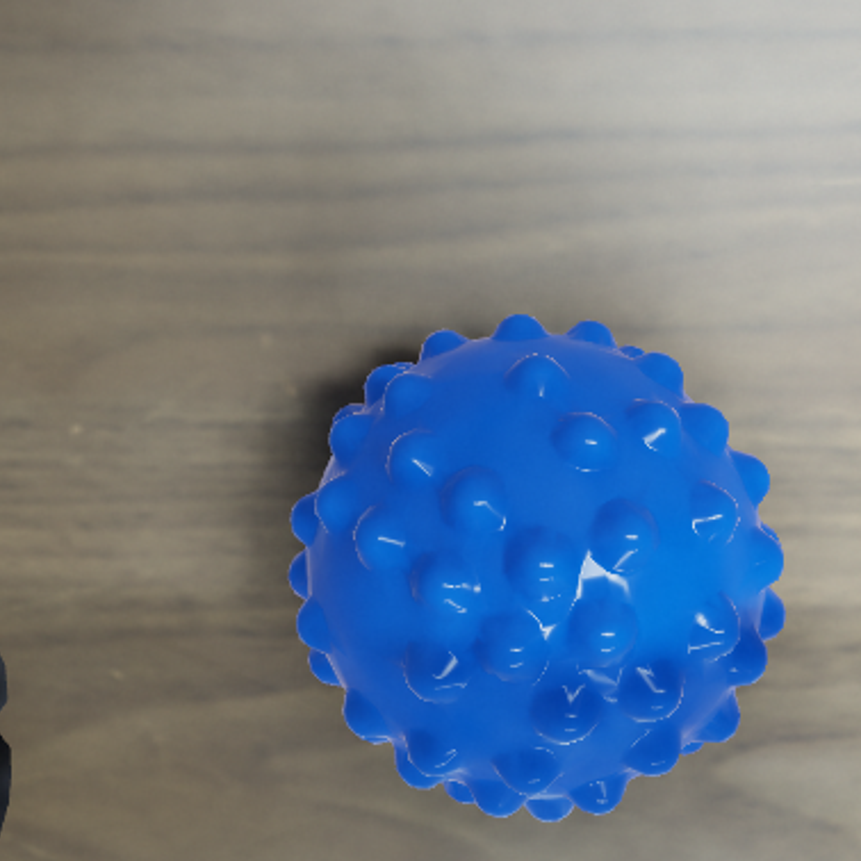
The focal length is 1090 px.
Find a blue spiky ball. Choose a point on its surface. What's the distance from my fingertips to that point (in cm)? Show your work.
Where the fingertips would meet: at (439, 717), depth ≈ 9.9 cm
Blue spiky ball: at (534, 474), depth ≈ 11.8 cm
Forward = object depth - fingertip depth = 11.8 - 9.9 = 1.9 cm
Right of the fingertips ≈ 1.1 cm
Down from the fingertips ≈ -2.0 cm
Straight-line distance = √(forward² + right² + down²) = √(1.9² + 1.1² + (-2.0)²) = 3.0 cm
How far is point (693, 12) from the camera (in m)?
0.158
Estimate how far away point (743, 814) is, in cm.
17.3
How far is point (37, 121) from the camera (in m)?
0.161
